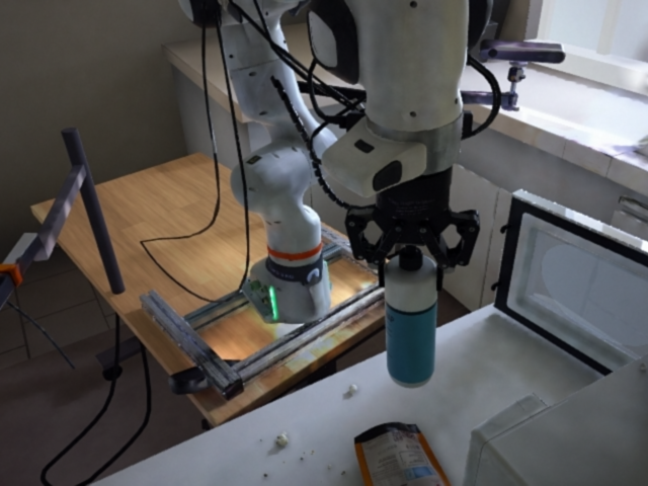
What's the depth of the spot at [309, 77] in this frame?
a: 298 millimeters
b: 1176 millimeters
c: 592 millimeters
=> c
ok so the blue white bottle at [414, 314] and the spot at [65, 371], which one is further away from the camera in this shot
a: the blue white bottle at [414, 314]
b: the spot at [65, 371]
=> b
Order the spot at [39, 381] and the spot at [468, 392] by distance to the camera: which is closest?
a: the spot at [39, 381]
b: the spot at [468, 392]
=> b
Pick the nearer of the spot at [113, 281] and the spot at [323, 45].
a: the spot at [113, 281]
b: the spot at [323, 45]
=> b
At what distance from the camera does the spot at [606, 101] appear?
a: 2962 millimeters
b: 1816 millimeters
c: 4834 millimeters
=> b
